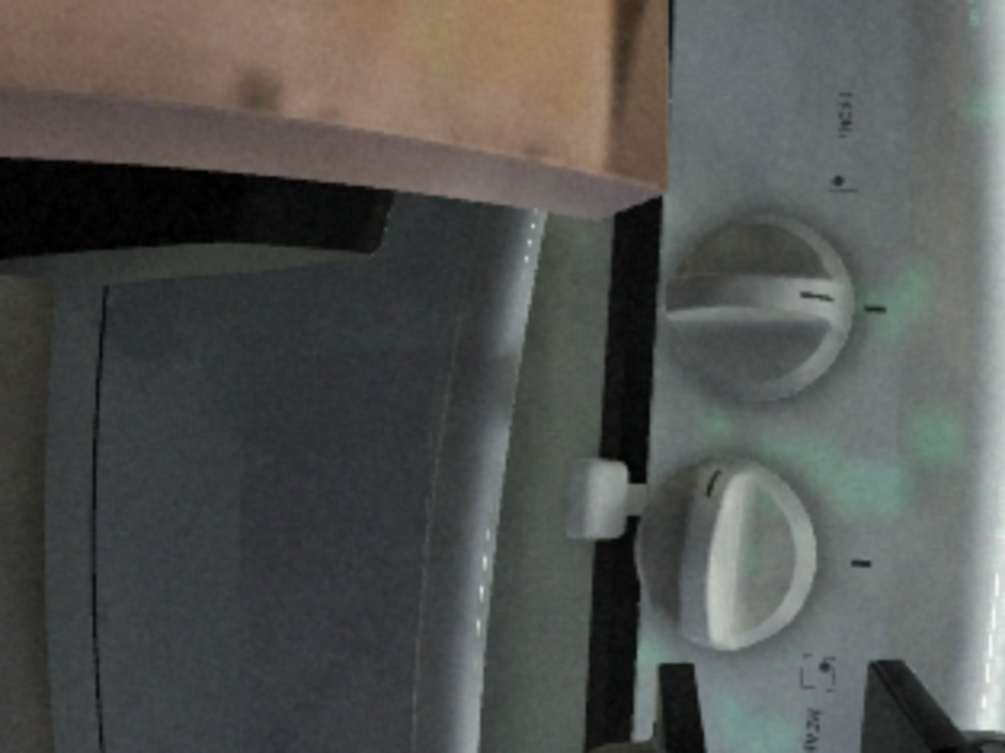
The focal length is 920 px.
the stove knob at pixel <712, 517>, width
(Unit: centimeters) 5.3 cm
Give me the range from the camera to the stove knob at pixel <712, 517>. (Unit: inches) 9.8 in
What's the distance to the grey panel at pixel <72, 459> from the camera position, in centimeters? 64.0 cm
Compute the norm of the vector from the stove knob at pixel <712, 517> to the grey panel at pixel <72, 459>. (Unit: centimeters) 61.7 cm
